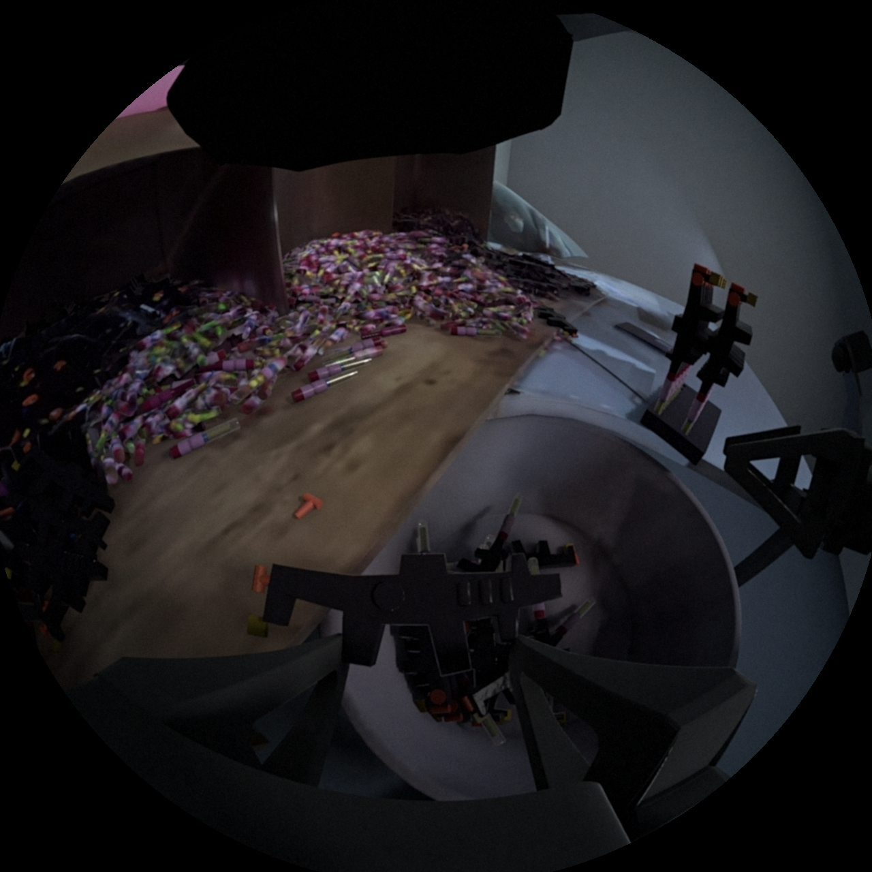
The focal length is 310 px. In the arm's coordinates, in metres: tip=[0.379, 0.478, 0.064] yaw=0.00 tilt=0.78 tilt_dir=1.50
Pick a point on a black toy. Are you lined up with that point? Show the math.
Black toy: pixel (687, 330)
Where the gripper would land, going straight down: (420, 677)
Gap right in the picture ≈ 0.223 m
Gap up in the picture ≈ 0.197 m
Picture right, in the arm's axes = (cos(yaw), sin(yaw)) = (cos(0.00), sin(0.00)) = (1.000, 0.000)
Picture up, in the arm's axes = (-sin(yaw), cos(yaw)) = (0.000, 1.000)
Move = gap right × picture right + gap up × picture up = 0.223 × (1.000, 0.000) + 0.197 × (0.000, 1.000) = (0.223, 0.197) m
Goal = tip + move = (0.379, 0.478) + (0.223, 0.197) = (0.602, 0.675) m
Distance to move = √(0.223² + 0.197²) = 0.298 m
Lined up (within 0.02 m)? 0.298 ≥ 0.02, so no
